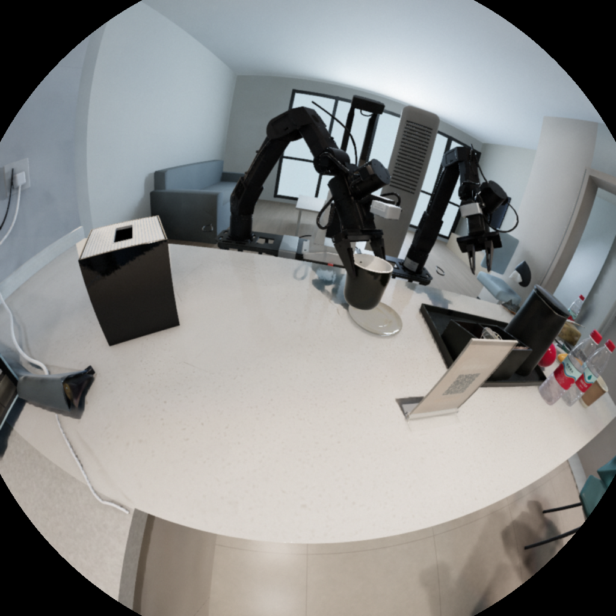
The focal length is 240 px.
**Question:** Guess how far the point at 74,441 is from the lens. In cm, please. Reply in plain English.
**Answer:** In this image, the depth of the point at 74,441 is roughly 16.0 cm.

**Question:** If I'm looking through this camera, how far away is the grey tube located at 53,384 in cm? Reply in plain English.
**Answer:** The grey tube located at 53,384 sits 15.0 cm from the camera.

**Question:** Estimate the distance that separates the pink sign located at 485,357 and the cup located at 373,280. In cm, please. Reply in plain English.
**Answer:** The pink sign located at 485,357 and the cup located at 373,280 are 23.9 cm apart.

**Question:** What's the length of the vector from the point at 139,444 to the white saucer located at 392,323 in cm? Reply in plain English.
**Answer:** The distance of the point at 139,444 from the white saucer located at 392,323 is about 46.8 cm.

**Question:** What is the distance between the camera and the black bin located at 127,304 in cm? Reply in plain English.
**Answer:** From the lens, the black bin located at 127,304 is about 27.9 cm away.

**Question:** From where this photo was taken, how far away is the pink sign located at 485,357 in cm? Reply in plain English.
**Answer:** The z-distance from the camera to the pink sign located at 485,357 is 22.5 cm.

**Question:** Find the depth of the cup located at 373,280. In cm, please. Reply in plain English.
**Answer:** From where the picture was taken, the cup located at 373,280 is about 41.9 cm away.

